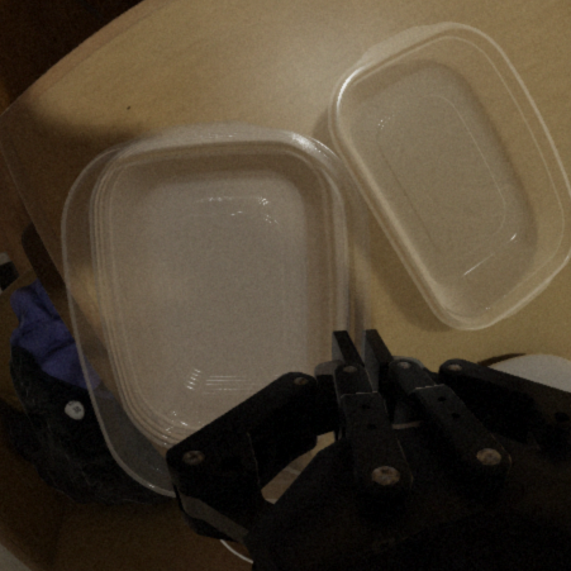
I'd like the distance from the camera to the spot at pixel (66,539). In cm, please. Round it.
Approximately 62 centimeters.

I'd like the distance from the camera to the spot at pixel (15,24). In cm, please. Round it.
Approximately 83 centimeters.

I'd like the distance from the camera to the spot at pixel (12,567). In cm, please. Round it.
Approximately 52 centimeters.

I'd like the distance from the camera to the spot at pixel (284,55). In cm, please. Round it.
Approximately 23 centimeters.

